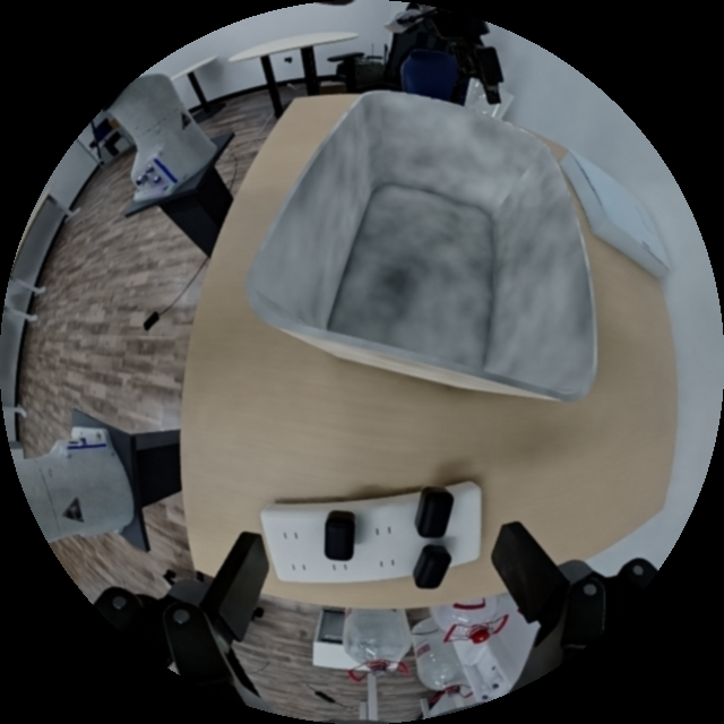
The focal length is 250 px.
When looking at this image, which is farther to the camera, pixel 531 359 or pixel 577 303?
pixel 531 359

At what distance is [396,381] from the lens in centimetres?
26.2

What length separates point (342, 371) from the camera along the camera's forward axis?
0.26 meters

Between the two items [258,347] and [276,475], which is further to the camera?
[258,347]

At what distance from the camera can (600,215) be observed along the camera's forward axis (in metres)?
0.27

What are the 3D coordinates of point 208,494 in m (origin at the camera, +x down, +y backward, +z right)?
(0.166, -0.240, -0.191)

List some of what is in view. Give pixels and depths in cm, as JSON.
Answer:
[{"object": "water jug", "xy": [422, 626], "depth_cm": 76.4}, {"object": "rectangular bin", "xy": [456, 272], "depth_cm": 27.6}, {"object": "power strip", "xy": [425, 534], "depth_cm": 17.9}, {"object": "cardboard box", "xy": [604, 226], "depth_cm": 26.9}]

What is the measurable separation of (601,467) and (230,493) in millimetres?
532

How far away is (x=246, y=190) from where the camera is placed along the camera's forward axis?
12.20 inches

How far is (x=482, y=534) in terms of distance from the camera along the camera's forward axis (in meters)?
0.23

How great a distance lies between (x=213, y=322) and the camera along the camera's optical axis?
27.4 centimetres

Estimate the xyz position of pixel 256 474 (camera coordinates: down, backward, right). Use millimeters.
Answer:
(127, -246, -120)

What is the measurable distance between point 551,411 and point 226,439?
40.2cm

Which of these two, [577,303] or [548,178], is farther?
[548,178]

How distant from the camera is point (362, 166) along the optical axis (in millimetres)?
231

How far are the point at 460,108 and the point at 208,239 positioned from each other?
0.63 meters

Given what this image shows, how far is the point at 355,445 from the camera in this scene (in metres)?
0.25

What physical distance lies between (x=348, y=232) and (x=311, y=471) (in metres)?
0.27
